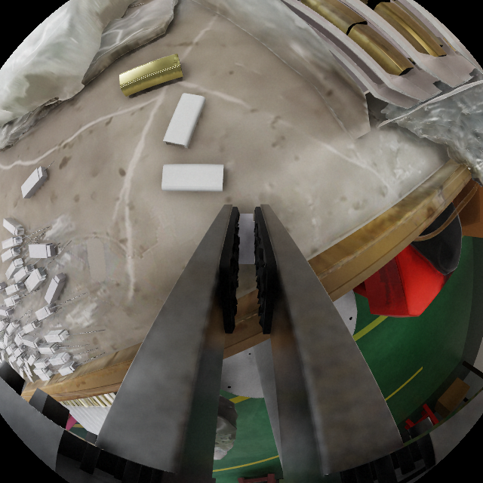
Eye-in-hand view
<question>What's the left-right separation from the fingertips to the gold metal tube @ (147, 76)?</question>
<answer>left 56 mm</answer>
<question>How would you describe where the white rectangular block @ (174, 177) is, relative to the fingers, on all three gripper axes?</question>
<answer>left 37 mm, up 23 mm, forward 13 mm</answer>
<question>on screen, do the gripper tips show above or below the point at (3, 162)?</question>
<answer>below</answer>
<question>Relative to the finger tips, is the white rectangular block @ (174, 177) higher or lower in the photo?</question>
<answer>higher</answer>
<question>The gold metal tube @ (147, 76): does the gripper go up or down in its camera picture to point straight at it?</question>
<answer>up</answer>
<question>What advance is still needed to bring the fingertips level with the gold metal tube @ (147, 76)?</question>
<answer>about 23 mm</answer>
